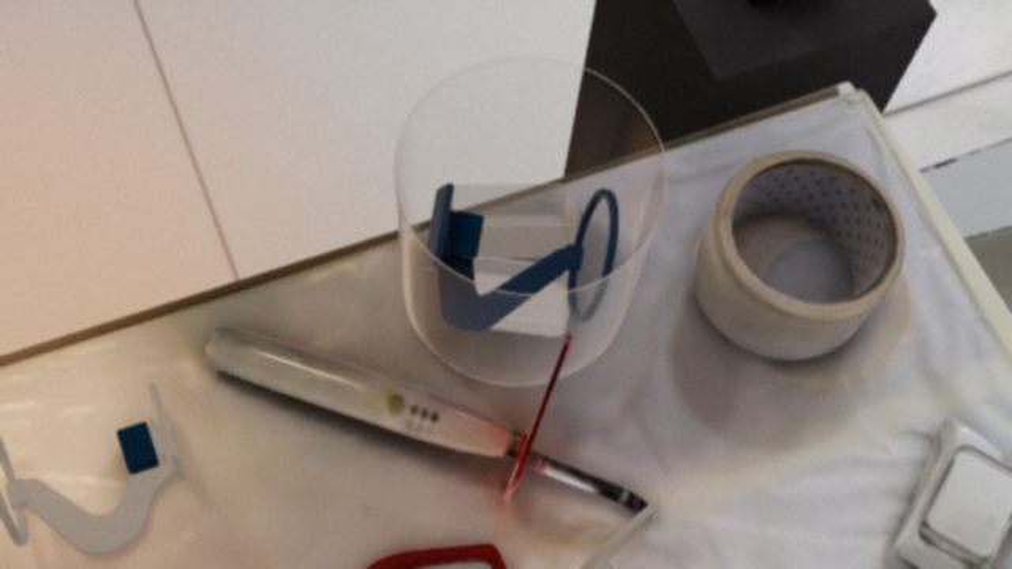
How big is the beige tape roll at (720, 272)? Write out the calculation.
Physical size ≈ 10.4 cm
Opposite edges: (751, 351), (847, 159)
Apparent size = sqrt((847 - 751)^2 + (351 - 159)^2) = 215 px
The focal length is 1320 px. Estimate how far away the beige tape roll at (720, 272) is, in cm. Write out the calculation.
Distance from the camera = focal length * physical size / apparent size = 1320 * 10.4 / 215 = 63.9 cm
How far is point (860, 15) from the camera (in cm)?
74.7
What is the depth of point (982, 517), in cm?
59.3
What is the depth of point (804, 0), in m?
0.749
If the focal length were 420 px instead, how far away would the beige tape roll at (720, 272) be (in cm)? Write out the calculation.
Distance from the camera = focal length * physical size / apparent size = 420 * 10.4 / 215 = 20.3 cm
